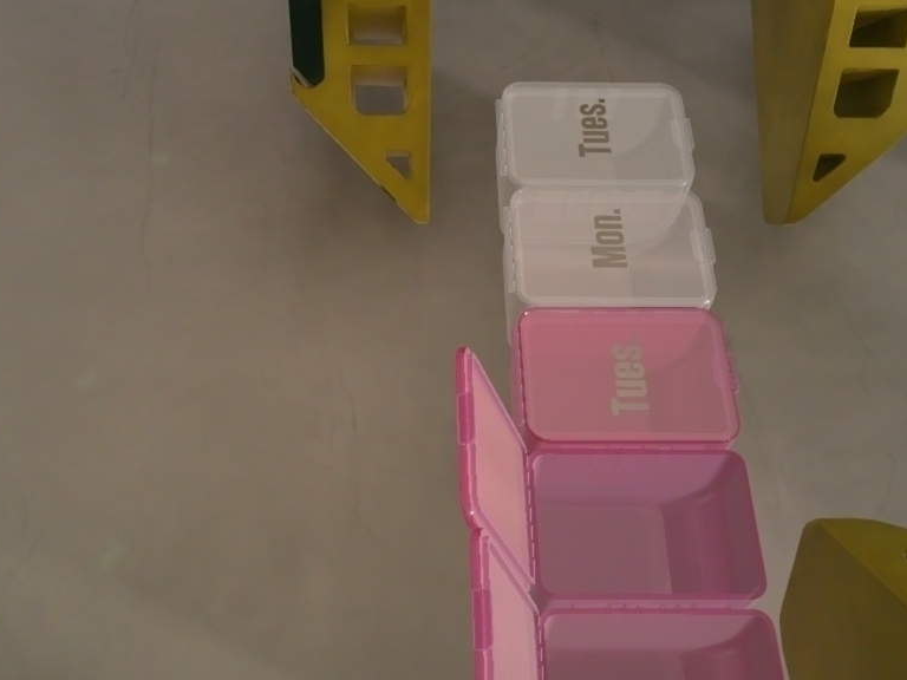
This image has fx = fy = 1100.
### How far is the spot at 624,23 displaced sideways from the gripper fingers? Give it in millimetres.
59 mm right

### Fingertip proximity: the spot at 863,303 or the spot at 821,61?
the spot at 821,61

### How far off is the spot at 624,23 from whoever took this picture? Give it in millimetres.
280 mm

